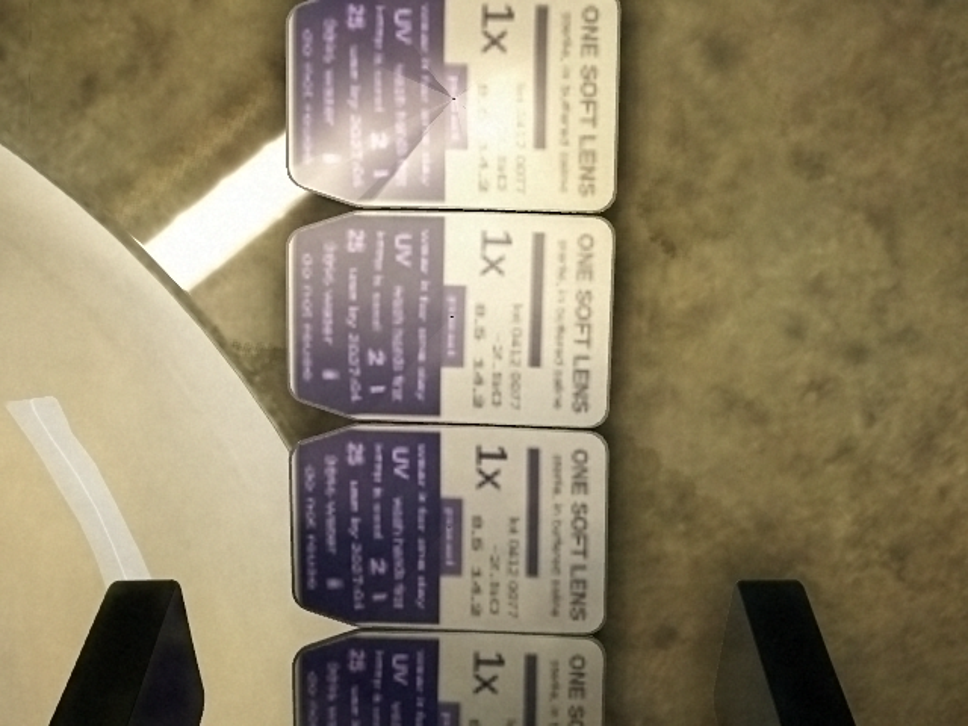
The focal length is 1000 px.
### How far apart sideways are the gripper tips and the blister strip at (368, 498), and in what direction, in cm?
1.3 cm left

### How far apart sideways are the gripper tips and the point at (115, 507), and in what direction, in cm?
9.7 cm left

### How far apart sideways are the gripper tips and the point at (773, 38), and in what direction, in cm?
4.4 cm right

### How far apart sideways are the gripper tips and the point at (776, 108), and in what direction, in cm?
4.5 cm right

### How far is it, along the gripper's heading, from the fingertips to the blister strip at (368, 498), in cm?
about 2.3 cm

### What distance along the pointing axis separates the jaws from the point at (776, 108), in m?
about 0.057 m

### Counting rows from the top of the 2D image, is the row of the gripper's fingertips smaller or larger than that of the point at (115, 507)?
larger

